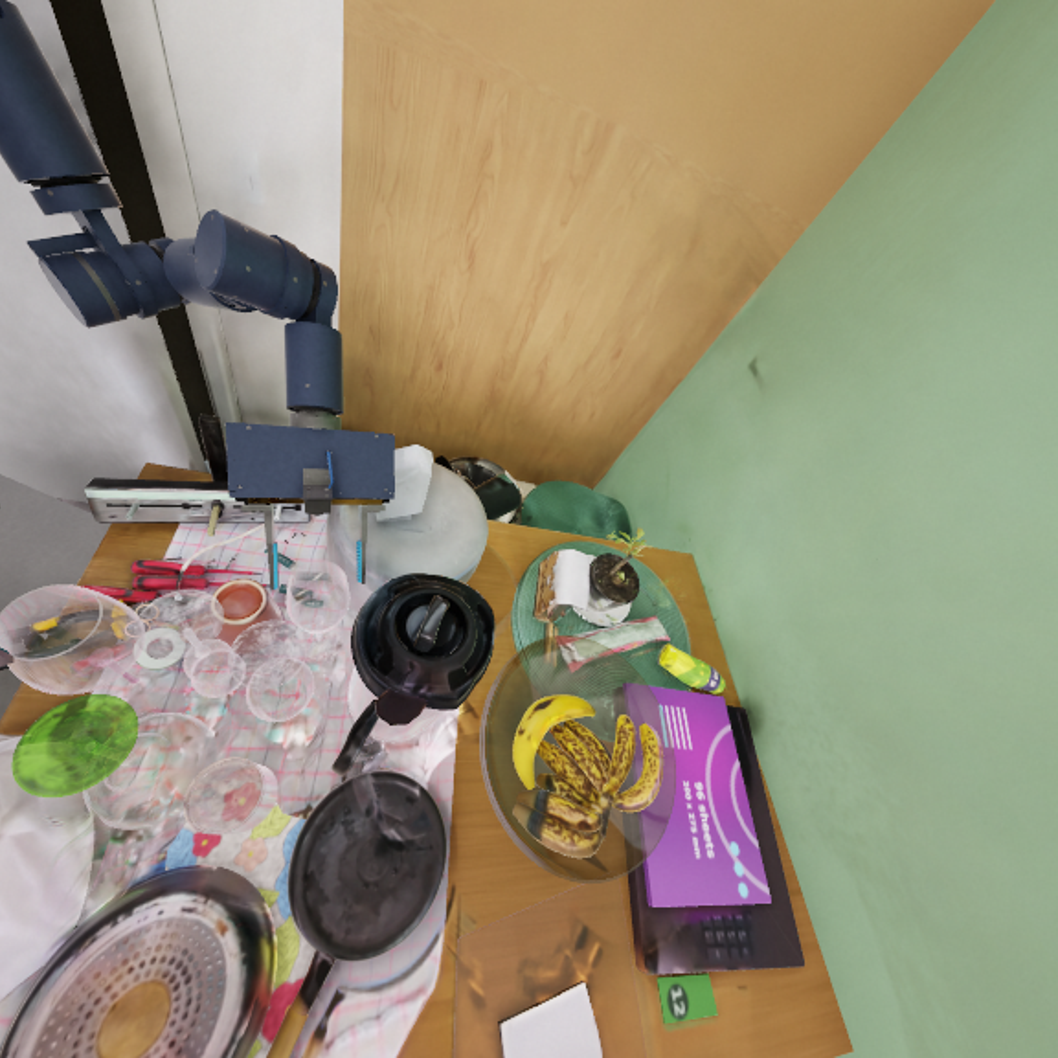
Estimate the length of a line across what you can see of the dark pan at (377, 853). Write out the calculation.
Real size ≈ 13.7 cm
Edges: (290, 909), (418, 924)
Apparent size = √((418 - 290)² + (924 - 909)²) = 129 px
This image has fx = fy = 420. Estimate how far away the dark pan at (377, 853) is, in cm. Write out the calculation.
Distance from the camera = focal length × real size / apparent size = 420 × 13.7 / 129 = 44.6 cm
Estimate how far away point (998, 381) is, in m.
0.55
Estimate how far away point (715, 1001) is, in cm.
55.8
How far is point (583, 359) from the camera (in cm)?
107.0
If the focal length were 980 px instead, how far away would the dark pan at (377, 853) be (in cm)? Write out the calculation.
Distance from the camera = focal length × real size / apparent size = 980 × 13.7 / 129 = 104.1 cm
